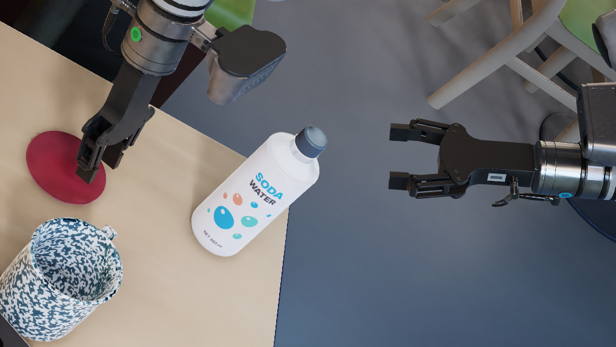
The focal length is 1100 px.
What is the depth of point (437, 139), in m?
1.167
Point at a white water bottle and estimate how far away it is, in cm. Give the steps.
Location: (216, 218)
Edges: (233, 172), (276, 216)
Size in pixels = √((276 - 233)² + (216 - 172)²) = 62 px
Real size ≈ 6.6 cm
Distance from the camera = focal length · real size / size in pixels = 1100 · 6.6 / 62 = 117.1 cm
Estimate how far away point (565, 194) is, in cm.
112.7
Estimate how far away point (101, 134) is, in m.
1.049
